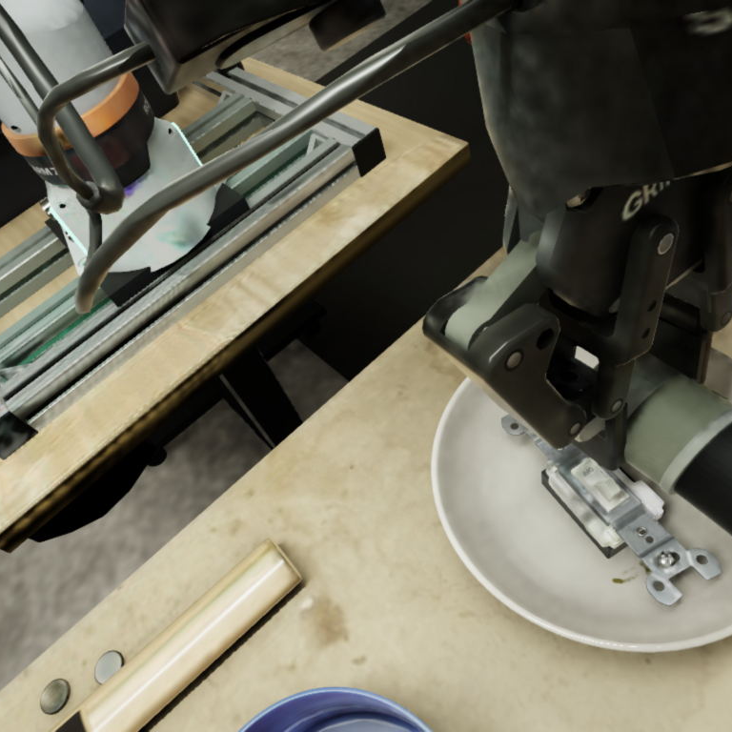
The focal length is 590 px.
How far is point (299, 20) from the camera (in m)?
0.163
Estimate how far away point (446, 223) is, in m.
1.794
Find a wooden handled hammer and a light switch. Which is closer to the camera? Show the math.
Wooden handled hammer: pixel (253, 588), depth ≈ 27.9 cm
Light switch: pixel (628, 512), depth ≈ 24.7 cm
Compare the depths: 24.7 < 27.9
Answer: light switch
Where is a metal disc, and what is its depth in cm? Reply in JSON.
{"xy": [59, 688], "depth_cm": 29.5}
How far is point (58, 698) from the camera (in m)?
0.293
